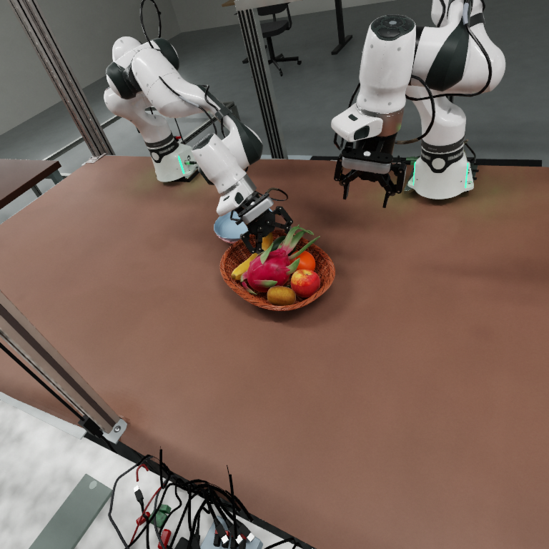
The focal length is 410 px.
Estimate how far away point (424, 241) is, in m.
1.12
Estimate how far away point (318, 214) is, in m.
1.32
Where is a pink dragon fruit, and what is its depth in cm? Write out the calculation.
Pixel: (279, 266)
Endpoints: (260, 291), (298, 225)
Apparent span = √((298 - 260)² + (291 - 225)²) = 76 px
True span ≈ 19.5 cm
Depth = focal length · true span / apparent span = 410 · 19.5 / 76 = 105.2 cm
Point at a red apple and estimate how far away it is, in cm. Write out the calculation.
Pixel: (304, 278)
Endpoints: (291, 283), (320, 283)
Apparent span = 320 - 291 = 29 px
True span ≈ 7.2 cm
Depth = focal length · true span / apparent span = 410 · 7.2 / 29 = 101.8 cm
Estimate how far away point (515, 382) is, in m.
0.78
